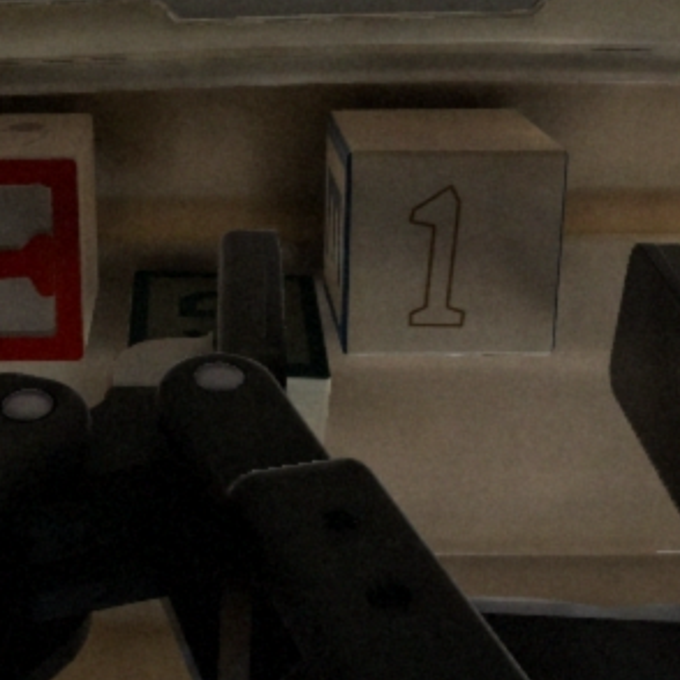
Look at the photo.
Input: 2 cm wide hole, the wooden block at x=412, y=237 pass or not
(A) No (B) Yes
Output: A
